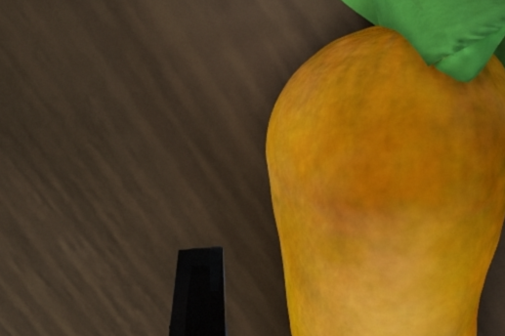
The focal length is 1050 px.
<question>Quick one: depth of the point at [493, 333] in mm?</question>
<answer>214 millimetres</answer>
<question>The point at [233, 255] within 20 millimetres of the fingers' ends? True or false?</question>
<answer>false</answer>
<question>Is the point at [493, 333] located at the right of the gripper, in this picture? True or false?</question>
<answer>true</answer>
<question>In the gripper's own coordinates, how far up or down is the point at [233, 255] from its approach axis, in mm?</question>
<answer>down by 11 millimetres</answer>
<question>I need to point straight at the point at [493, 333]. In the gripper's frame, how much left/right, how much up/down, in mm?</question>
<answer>right by 21 millimetres, then down by 30 millimetres</answer>
